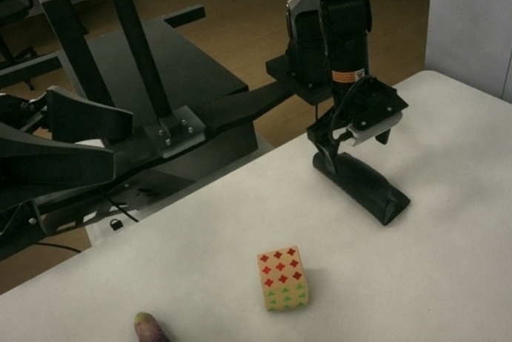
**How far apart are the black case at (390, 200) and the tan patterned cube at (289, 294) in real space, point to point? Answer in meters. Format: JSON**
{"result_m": 0.213}

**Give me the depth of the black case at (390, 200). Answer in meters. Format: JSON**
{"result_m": 0.631}

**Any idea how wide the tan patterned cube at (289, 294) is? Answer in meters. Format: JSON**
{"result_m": 0.056}

